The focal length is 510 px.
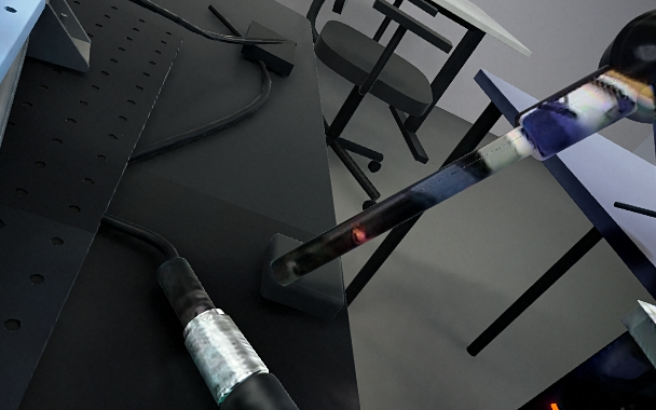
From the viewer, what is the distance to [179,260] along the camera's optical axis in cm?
25.4

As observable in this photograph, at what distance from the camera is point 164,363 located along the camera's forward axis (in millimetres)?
236

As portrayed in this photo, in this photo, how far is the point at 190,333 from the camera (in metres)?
0.230

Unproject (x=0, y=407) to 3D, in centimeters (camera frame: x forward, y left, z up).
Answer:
(17.7, 11.5, -7.1)

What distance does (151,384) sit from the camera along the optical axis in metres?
0.225

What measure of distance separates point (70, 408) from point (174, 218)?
0.134 meters

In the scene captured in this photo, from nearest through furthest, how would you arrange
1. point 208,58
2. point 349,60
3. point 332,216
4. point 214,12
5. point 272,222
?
point 272,222 → point 332,216 → point 208,58 → point 214,12 → point 349,60

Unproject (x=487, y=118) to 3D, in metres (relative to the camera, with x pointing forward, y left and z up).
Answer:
(1.078, -0.338, 0.185)

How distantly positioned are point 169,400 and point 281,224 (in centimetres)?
16.2

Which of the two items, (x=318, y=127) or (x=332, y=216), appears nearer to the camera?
(x=332, y=216)

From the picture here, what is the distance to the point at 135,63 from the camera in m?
0.409

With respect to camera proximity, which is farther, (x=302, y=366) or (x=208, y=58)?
(x=208, y=58)

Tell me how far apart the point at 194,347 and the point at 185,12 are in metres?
0.469

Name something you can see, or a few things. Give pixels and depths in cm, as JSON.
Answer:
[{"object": "black cylindrical handle", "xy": [242, 388], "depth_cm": 21.2}]

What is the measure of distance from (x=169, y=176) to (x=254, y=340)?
0.134m

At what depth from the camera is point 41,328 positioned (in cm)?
20.6

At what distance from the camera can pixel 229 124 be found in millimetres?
437

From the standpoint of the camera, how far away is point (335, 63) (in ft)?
5.374
